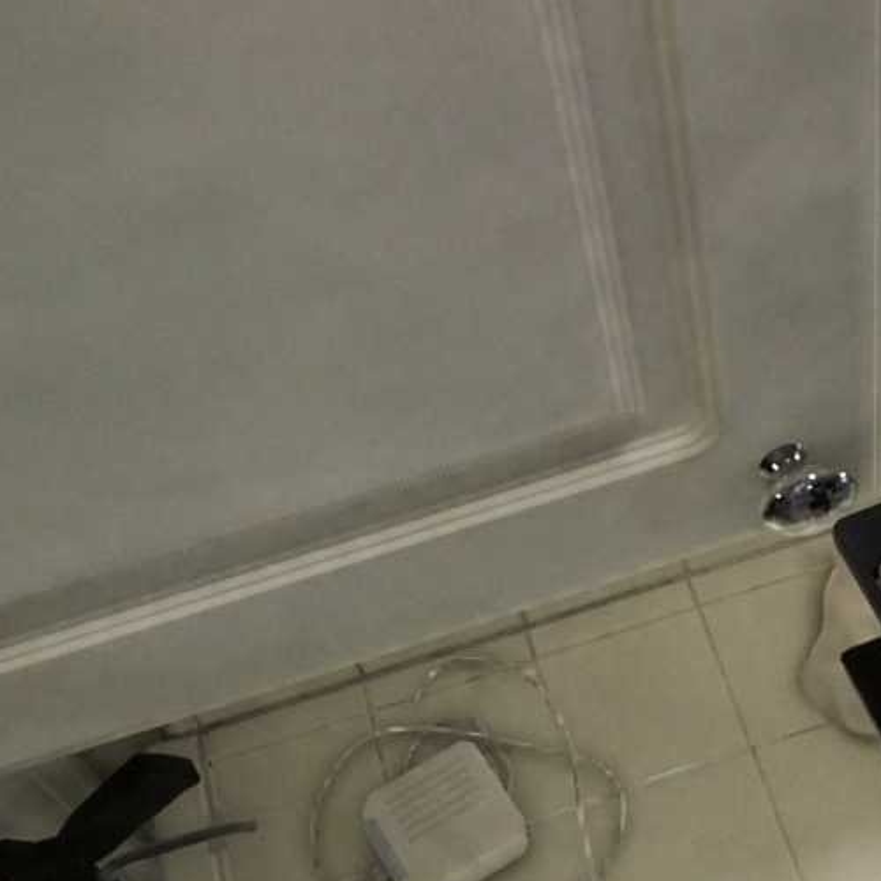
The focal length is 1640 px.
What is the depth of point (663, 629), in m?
1.062
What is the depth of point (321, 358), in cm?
40.6
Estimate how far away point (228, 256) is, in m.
0.372
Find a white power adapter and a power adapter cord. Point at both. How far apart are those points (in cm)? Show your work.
White power adapter: at (455, 830), depth ≈ 96.8 cm
Power adapter cord: at (578, 786), depth ≈ 91.5 cm
Gap across the image ≈ 8.2 cm
Depth gap = 96.8 − 91.5 = 5.3 cm
Distance = √(gap across the image² + depth gap²) = √(8.2² + 5.3²) = 9.8 cm
